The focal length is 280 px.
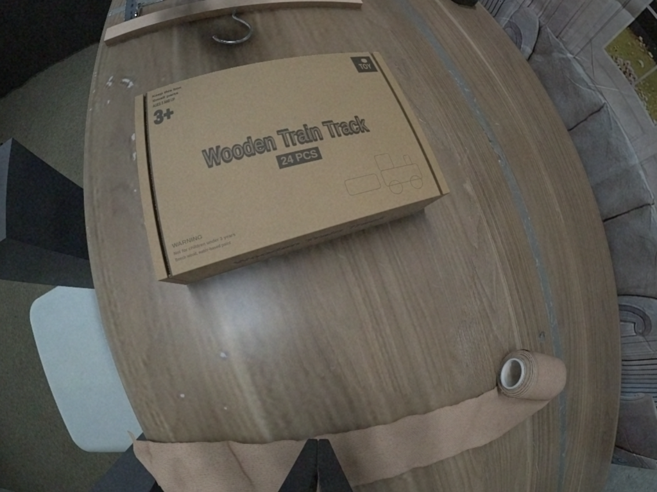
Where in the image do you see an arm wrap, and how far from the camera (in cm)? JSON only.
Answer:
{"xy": [522, 369], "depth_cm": 21.5}

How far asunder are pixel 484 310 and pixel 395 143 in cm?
19.3

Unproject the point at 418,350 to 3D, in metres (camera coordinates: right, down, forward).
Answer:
(0.082, 0.096, 0.238)

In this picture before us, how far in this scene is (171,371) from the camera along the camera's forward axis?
0.632 feet

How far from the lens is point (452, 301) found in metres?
0.25

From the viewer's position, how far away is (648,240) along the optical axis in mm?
269

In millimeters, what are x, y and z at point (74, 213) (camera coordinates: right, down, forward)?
(-418, -54, 333)

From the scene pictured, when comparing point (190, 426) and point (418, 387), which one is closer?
point (190, 426)

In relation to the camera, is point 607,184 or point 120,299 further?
point 607,184

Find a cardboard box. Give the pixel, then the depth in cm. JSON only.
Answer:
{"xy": [201, 195], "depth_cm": 16.2}

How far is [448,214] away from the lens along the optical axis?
0.884 feet

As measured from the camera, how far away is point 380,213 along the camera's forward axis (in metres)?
0.19

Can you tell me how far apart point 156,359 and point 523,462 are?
1.509 ft

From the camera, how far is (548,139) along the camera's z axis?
345 mm

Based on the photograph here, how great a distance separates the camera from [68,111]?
0.96m

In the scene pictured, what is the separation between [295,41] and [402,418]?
0.41m

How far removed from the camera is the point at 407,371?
9.17 inches

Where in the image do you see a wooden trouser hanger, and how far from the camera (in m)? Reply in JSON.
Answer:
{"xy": [183, 15], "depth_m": 0.237}

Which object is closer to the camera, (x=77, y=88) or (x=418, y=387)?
(x=418, y=387)

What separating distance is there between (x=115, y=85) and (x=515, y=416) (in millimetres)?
586
